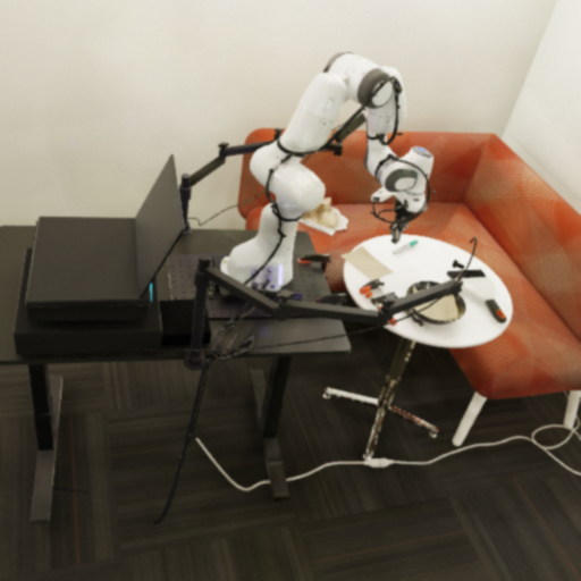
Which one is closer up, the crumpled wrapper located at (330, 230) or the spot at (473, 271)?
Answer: spot at (473, 271)
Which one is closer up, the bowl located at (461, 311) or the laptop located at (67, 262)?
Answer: laptop
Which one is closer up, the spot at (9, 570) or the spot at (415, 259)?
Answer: spot at (9, 570)
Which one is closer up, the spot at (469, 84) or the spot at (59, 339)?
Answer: spot at (59, 339)
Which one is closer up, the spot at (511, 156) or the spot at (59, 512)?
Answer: spot at (59, 512)
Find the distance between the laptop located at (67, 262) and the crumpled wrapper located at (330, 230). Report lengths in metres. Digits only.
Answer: 1.47
